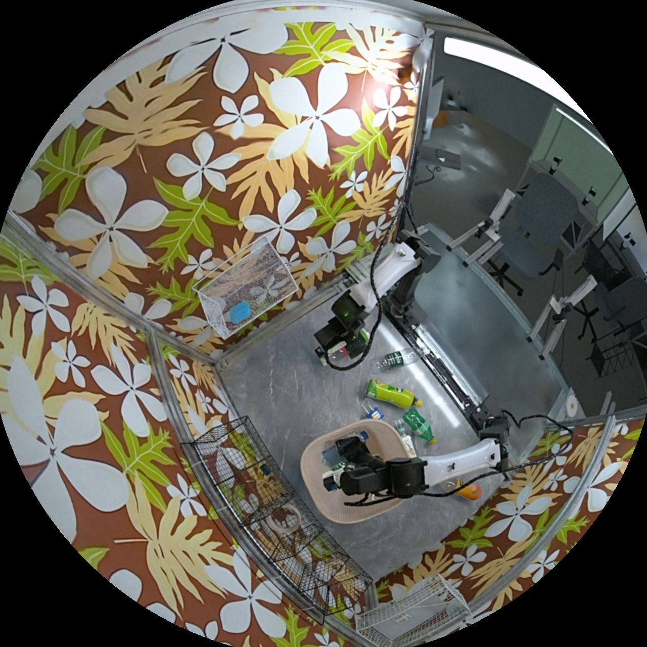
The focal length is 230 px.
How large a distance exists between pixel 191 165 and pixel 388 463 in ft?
2.37

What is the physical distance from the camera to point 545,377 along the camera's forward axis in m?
0.72

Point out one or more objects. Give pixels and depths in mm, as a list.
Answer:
- black wire basket (226,433): 514 mm
- white mesh basket (219,331): 607 mm
- yellow green plastic bottle (408,397): 721 mm
- clear plastic bottle (390,361): 780 mm

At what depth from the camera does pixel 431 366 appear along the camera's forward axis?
0.81 m

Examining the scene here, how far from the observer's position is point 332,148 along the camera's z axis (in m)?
0.47

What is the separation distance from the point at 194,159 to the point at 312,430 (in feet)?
2.81

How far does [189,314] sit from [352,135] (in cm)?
70.8

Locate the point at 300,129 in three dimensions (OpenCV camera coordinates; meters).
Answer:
(-0.050, -0.425, 0.379)

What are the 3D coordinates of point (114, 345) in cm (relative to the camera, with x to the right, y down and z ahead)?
(-48.6, 5.2, 38.1)

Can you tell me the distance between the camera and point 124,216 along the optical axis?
306mm

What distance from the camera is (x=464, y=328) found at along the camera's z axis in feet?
2.81

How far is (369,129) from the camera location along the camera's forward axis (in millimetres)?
454

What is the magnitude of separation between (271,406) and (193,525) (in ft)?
1.82

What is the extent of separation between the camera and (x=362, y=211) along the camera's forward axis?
73.3 cm

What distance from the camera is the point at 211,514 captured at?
0.33 metres

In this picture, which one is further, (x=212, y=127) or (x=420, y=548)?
(x=420, y=548)

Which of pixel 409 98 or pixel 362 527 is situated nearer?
pixel 409 98
